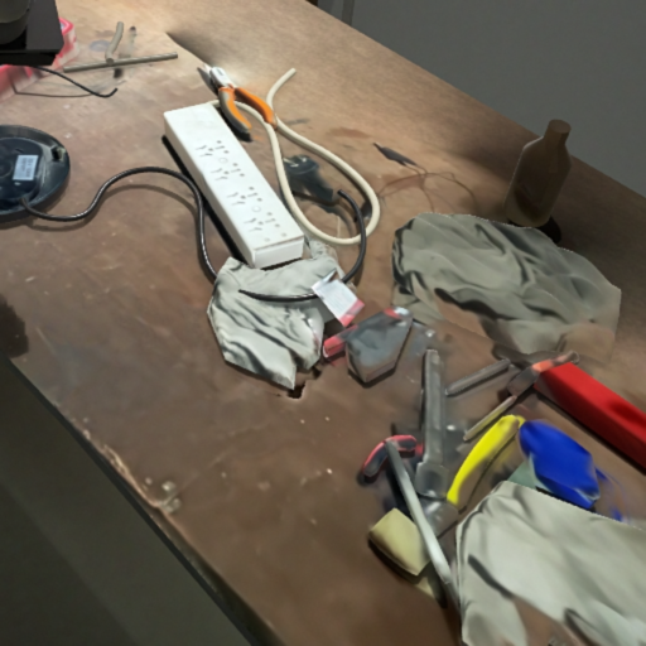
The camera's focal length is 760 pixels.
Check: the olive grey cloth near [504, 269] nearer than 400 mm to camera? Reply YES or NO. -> NO
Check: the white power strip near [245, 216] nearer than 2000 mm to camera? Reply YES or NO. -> YES
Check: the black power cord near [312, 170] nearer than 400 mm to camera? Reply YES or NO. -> NO
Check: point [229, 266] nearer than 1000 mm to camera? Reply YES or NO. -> YES
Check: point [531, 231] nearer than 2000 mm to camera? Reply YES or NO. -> YES
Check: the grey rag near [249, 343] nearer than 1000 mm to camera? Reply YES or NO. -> YES
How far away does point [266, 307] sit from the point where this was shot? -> 748 mm
